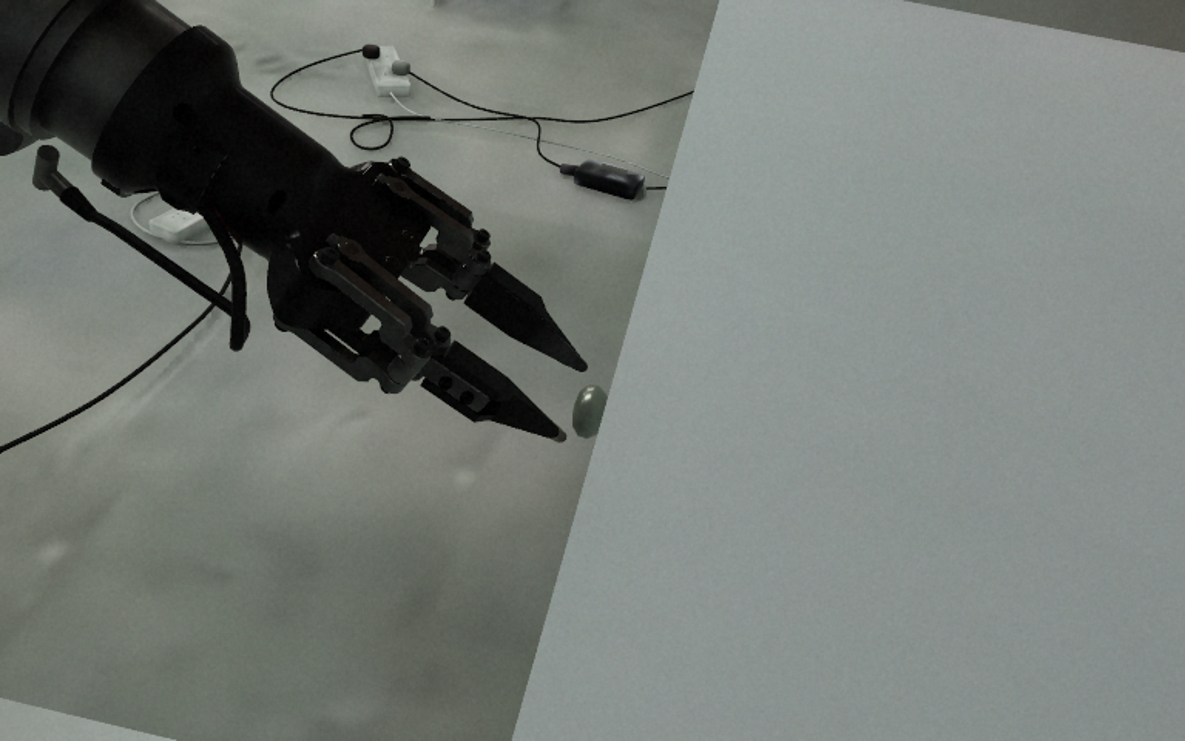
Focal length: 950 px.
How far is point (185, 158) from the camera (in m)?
0.34
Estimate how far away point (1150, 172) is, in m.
0.34
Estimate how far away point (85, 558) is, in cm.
107.0
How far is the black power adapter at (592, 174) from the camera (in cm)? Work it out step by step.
Physical size ≈ 17.4 cm
Edge pixels: (561, 165), (641, 188)
Size in pixels = √((641 − 561)² + (188 − 165)²) = 83 px
Distance = focal length × physical size / size in pixels = 950 × 17.4 / 83 = 199.2 cm
